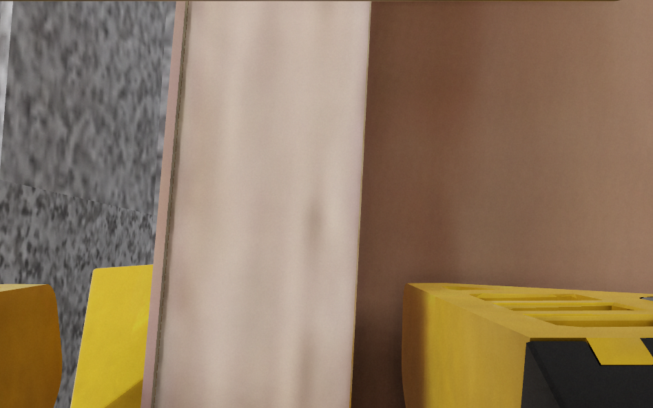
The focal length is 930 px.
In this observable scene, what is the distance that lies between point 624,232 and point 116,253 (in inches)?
21.23

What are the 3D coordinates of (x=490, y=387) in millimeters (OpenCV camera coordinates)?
(12, 14, 71)

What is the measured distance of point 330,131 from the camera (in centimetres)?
9.8

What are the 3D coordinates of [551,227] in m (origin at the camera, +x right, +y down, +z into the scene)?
(0.035, 0.004, 0.144)

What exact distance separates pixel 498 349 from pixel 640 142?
0.292ft

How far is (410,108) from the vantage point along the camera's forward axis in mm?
147

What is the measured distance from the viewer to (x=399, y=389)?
140 mm

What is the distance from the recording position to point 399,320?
0.142m

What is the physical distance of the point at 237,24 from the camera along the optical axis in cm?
10.0

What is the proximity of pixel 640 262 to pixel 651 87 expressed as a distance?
0.028 m

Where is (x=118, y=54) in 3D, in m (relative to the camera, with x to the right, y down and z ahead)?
(-0.143, -0.103, 0.638)

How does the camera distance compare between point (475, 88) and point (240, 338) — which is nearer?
point (240, 338)

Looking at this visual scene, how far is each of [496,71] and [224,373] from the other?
7.7 cm

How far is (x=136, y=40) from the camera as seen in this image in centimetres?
67.0

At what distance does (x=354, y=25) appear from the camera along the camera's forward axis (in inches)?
3.92

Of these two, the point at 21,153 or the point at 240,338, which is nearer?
the point at 240,338

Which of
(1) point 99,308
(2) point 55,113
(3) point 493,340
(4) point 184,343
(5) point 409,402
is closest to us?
(3) point 493,340

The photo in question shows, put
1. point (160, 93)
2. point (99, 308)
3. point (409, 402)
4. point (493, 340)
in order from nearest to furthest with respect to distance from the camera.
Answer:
1. point (493, 340)
2. point (409, 402)
3. point (99, 308)
4. point (160, 93)

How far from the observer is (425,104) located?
0.484 feet

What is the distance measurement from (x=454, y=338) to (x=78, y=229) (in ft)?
1.728

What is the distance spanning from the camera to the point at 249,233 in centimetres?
9.6

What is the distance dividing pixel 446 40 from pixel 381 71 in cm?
1.2
